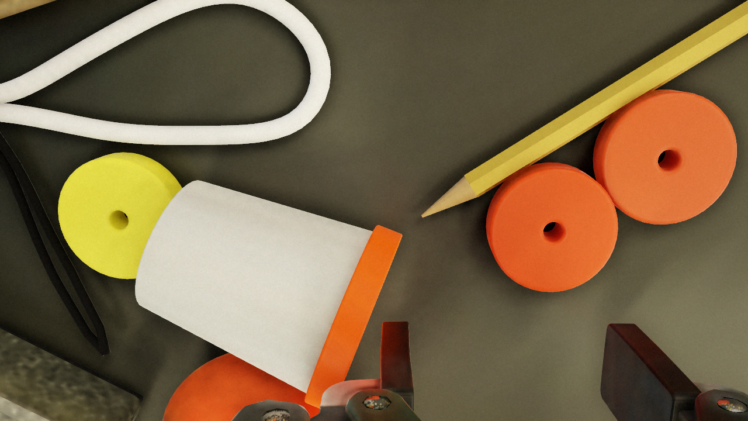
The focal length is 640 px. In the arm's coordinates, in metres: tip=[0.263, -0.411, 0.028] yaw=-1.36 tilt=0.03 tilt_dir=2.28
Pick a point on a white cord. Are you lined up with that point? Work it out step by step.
White cord: pixel (136, 20)
Where the gripper would land: (491, 315)
Offset right in the picture ≈ -0.097 m
Offset up in the picture ≈ 0.084 m
Picture right, in the arm's axes = (cos(yaw), sin(yaw)) = (cos(-1.36), sin(-1.36)) = (0.209, -0.978)
Picture up, in the arm's axes = (-sin(yaw), cos(yaw)) = (0.978, 0.209)
Move = offset right * picture right + offset up * picture up = -0.097 * (0.209, -0.978) + 0.084 * (0.978, 0.209) = (0.062, 0.112) m
Target = tip + move = (0.263, -0.411) + (0.062, 0.112) = (0.325, -0.299) m
Length of the move = sqrt(0.062^2 + 0.112^2) = 0.128 m
Lined up (within 0.02 m)? 0.128 >= 0.02, so no
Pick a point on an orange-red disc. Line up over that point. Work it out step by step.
Orange-red disc: pixel (576, 217)
Where the gripper would land: (491, 315)
Offset right in the picture ≈ 0.019 m
Offset up in the picture ≈ 0.033 m
Picture right, in the arm's axes = (cos(yaw), sin(yaw)) = (cos(-1.36), sin(-1.36)) = (0.209, -0.978)
Picture up, in the arm's axes = (-sin(yaw), cos(yaw)) = (0.978, 0.209)
Move = offset right * picture right + offset up * picture up = 0.019 * (0.209, -0.978) + 0.033 * (0.978, 0.209) = (0.036, -0.012) m
Target = tip + move = (0.263, -0.411) + (0.036, -0.012) = (0.299, -0.423) m
Length of the move = sqrt(0.036^2 + (-0.012)^2) = 0.038 m
Lined up before the move (within 0.02 m)? 0.038 >= 0.02, so no
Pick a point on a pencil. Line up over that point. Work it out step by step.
Pencil: pixel (733, 30)
Where the gripper would land: (491, 315)
Offset right in the picture ≈ 0.055 m
Offset up in the picture ≈ 0.081 m
Picture right, in the arm's axes = (cos(yaw), sin(yaw)) = (cos(-1.36), sin(-1.36)) = (0.209, -0.978)
Picture up, in the arm's axes = (-sin(yaw), cos(yaw)) = (0.978, 0.209)
Move = offset right * picture right + offset up * picture up = 0.055 * (0.209, -0.978) + 0.081 * (0.978, 0.209) = (0.091, -0.037) m
Target = tip + move = (0.263, -0.411) + (0.091, -0.037) = (0.354, -0.448) m
Length of the move = sqrt(0.091^2 + (-0.037)^2) = 0.098 m
Lined up before the move (within 0.02 m)? 0.098 >= 0.02, so no
